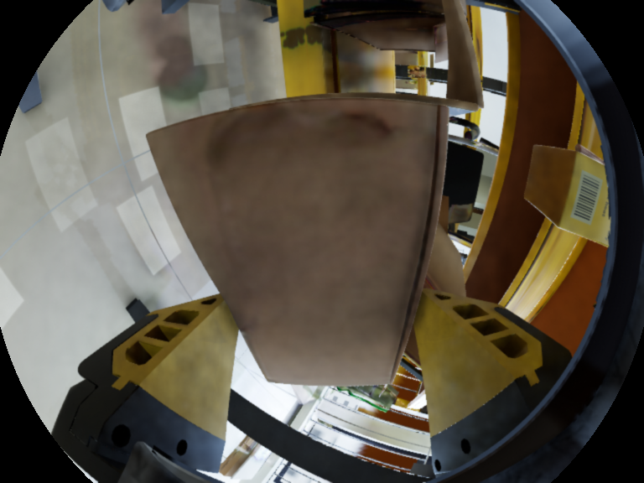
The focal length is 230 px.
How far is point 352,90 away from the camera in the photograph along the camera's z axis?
10.99 inches

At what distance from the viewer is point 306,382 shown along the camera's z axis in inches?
4.56

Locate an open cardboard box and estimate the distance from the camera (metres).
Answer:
(356, 179), 0.062 metres

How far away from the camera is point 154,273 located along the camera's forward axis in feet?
1.441

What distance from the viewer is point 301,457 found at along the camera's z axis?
0.183m

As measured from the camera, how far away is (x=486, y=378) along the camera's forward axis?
0.041 meters

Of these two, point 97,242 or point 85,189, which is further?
point 97,242

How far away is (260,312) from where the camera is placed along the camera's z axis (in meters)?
0.085

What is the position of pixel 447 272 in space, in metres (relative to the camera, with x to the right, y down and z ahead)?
(0.147, 0.037, 0.241)

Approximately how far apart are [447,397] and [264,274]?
7.7cm

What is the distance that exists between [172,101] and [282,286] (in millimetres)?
536

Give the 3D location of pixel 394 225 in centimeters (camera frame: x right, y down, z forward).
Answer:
(2.3, -0.5, 7.1)

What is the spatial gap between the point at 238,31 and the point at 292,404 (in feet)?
6.969

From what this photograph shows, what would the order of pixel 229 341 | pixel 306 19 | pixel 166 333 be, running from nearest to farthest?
pixel 166 333
pixel 229 341
pixel 306 19

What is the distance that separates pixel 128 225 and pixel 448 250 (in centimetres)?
58.5

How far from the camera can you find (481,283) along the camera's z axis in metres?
0.532

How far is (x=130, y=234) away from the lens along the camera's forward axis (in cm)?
36.7

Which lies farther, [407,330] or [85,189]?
[85,189]
